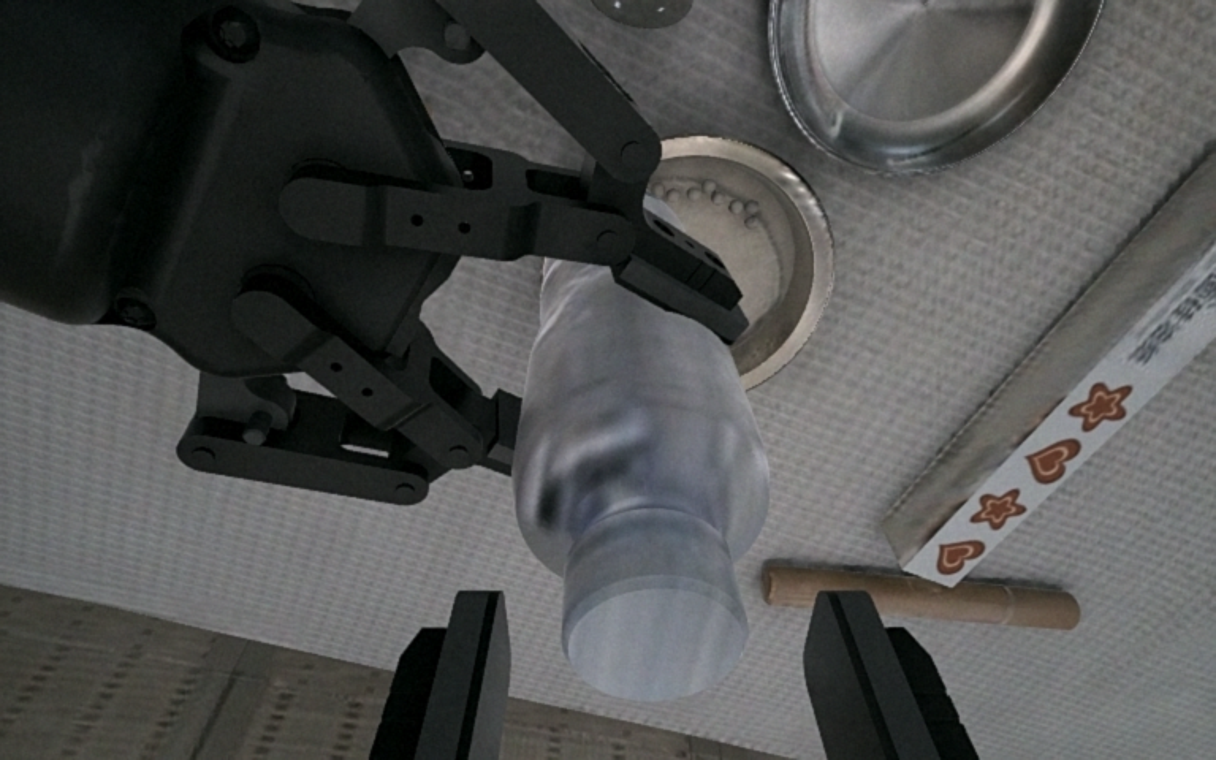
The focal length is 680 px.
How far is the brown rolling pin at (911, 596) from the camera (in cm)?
48.6
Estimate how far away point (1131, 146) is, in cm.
33.0
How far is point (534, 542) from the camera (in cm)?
14.2
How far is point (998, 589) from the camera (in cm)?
47.8
